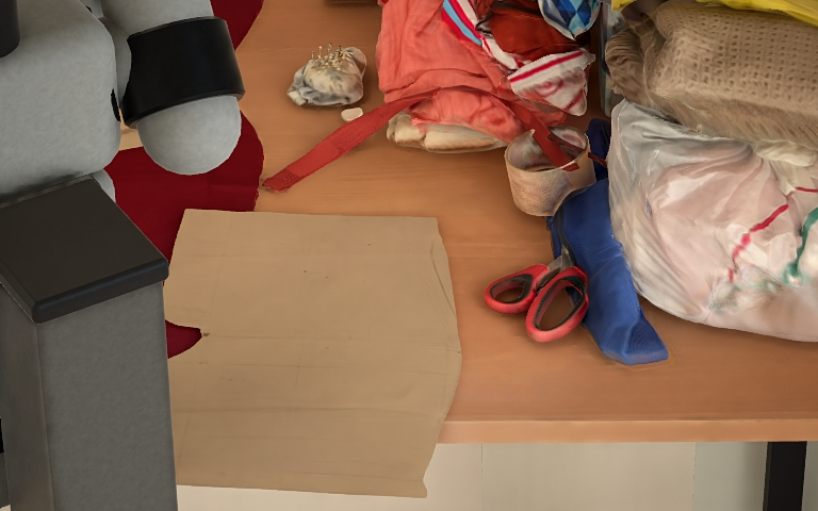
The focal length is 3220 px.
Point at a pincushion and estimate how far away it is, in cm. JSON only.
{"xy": [343, 71], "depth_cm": 317.4}
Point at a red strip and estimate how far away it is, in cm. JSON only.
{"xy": [310, 162], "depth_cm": 310.0}
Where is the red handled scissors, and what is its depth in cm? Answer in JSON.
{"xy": [563, 262], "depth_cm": 294.9}
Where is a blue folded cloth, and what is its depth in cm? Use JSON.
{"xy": [585, 244], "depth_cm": 293.1}
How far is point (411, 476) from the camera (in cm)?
272.3
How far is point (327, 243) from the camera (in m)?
2.987
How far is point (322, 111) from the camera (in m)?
3.176
